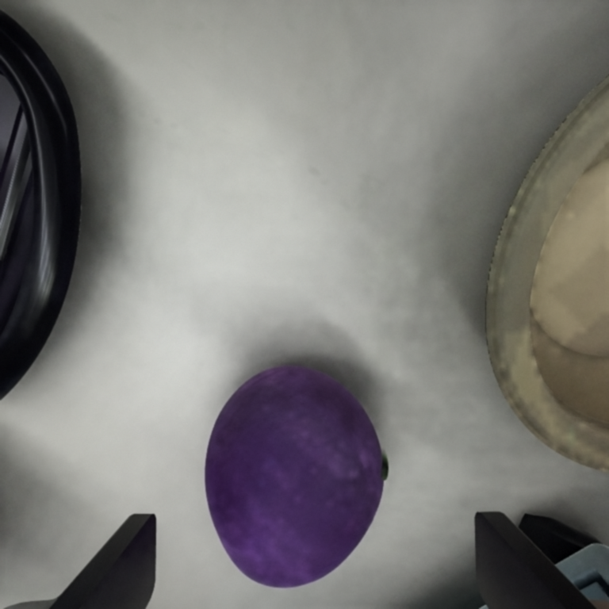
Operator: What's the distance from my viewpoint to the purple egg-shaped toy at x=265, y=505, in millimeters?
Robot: Roughly 109 millimeters.
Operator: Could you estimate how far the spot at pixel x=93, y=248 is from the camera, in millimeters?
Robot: Somewhere near 145 millimeters.
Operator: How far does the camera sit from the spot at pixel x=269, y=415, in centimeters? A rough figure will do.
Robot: Looks like 12 centimeters.
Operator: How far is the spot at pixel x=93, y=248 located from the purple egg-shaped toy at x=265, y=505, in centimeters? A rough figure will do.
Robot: Approximately 12 centimeters.
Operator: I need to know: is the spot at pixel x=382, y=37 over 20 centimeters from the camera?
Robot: nope
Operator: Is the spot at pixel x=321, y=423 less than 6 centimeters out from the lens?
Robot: nope
